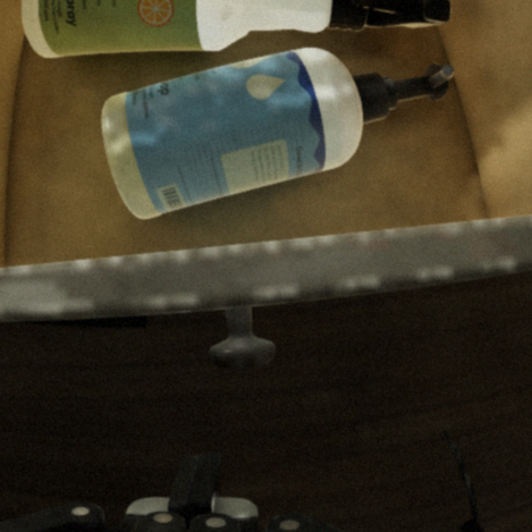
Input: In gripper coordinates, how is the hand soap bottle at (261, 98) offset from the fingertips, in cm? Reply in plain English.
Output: My fingers reach the hand soap bottle at (261, 98) once I move 2.1 cm to the right, 15.2 cm up and 3.7 cm forward.
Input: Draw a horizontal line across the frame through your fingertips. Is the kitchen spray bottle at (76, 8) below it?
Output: No.
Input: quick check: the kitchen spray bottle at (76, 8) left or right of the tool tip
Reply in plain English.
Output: From the hand's current position, the kitchen spray bottle at (76, 8) is to the left.
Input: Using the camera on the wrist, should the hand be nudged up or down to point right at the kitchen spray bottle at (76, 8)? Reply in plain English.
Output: For the fingers to point right at the kitchen spray bottle at (76, 8), the wrist-cam view says move up.
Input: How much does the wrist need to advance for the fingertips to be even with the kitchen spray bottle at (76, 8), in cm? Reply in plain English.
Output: Counting only the direction the gripper points, the kitchen spray bottle at (76, 8) is ahead of the jaw tips by 5.3 cm.
